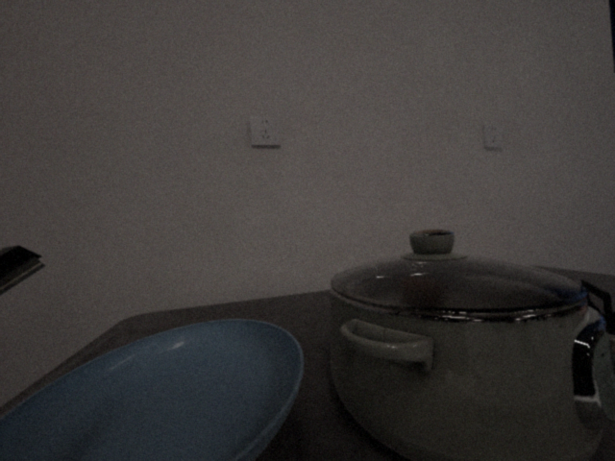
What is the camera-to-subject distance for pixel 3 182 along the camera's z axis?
0.614 m

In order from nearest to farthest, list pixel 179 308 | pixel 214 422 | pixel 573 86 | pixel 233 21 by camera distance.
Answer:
pixel 214 422 < pixel 179 308 < pixel 233 21 < pixel 573 86

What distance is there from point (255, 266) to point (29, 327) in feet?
1.836

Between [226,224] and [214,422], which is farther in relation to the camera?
[226,224]

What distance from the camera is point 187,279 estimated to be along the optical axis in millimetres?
708

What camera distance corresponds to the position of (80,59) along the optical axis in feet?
2.152

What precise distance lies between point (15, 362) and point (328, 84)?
3.703ft

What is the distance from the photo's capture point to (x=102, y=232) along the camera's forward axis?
26.03 inches

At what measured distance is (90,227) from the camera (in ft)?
2.150

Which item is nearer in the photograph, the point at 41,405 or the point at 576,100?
the point at 41,405

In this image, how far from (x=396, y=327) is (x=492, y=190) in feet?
3.354

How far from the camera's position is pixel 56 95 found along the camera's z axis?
64.2cm

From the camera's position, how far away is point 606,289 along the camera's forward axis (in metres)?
0.634

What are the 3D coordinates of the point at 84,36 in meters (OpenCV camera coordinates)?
(-0.583, -0.507, 0.659)

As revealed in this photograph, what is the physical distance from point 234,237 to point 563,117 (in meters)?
1.418

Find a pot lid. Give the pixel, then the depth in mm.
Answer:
[442, 272], 230 mm

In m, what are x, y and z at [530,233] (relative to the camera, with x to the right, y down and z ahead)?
(0.892, 0.013, 1.009)

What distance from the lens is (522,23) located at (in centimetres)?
101.6
